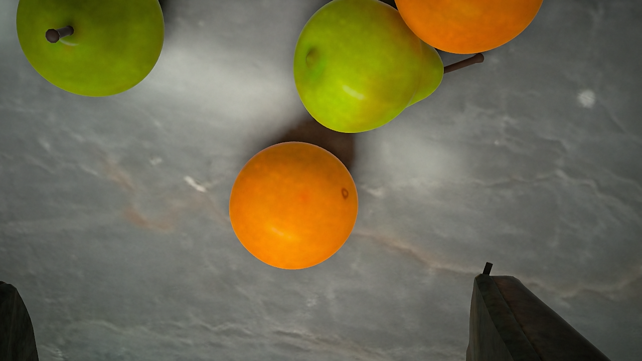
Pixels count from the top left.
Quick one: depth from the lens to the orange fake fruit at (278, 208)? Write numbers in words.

One hundred seventy-seven millimetres.

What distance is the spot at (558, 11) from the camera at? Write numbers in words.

One hundred eighty-two millimetres.

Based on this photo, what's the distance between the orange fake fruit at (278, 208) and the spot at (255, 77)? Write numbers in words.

Thirty-seven millimetres.

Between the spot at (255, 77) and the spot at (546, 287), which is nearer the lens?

The spot at (255, 77).

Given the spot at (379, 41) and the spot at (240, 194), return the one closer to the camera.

The spot at (379, 41).

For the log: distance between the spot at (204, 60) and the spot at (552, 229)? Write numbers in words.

One hundred eight millimetres.

